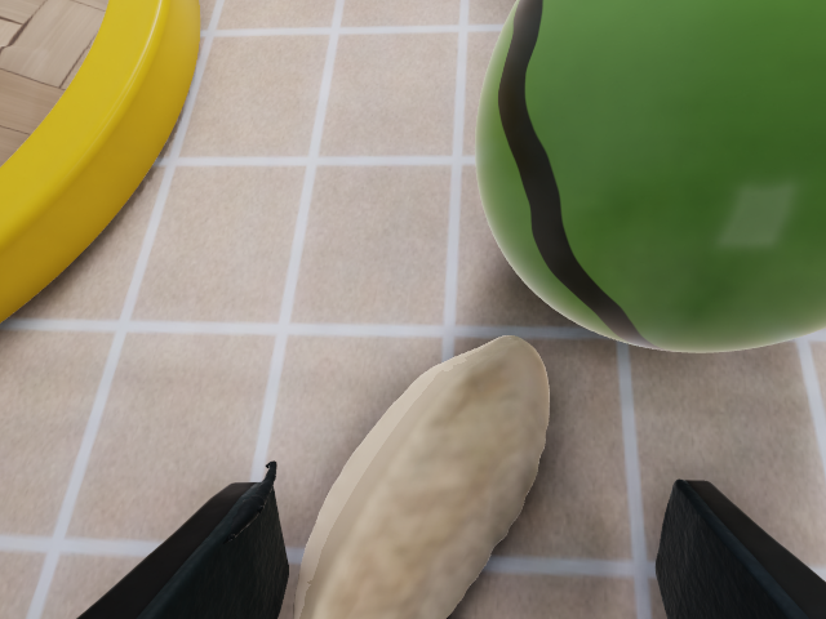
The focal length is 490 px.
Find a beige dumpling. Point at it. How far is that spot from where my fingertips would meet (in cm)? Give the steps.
Where the fingertips would meet: pixel (468, 521), depth ≈ 8.0 cm
Beige dumpling: pixel (480, 476), depth ≈ 8.6 cm
Ahead = object depth − fingertip depth = 8.6 − 8.0 = 0.6 cm
Right of the fingertips ≈ 0.2 cm
Down from the fingertips ≈ -0.5 cm
Distance = √(ahead² + right² + down²) = √(0.6² + 0.2² + (-0.5)²) = 0.8 cm
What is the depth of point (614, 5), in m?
0.05
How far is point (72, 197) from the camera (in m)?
0.12
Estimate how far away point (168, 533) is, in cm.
10.0
